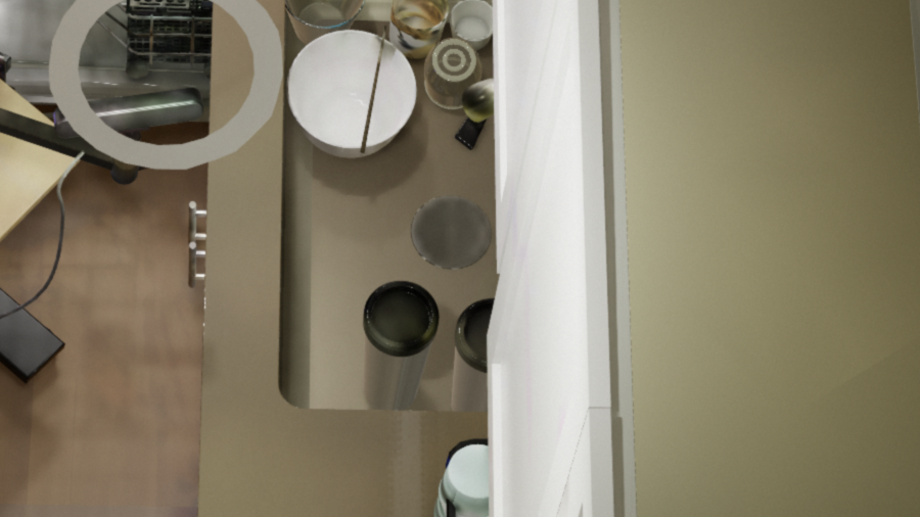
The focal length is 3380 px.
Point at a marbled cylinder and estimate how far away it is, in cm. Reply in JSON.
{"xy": [430, 12], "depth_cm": 470.3}
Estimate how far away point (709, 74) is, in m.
2.93
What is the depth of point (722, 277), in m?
2.83
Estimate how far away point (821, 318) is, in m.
2.82
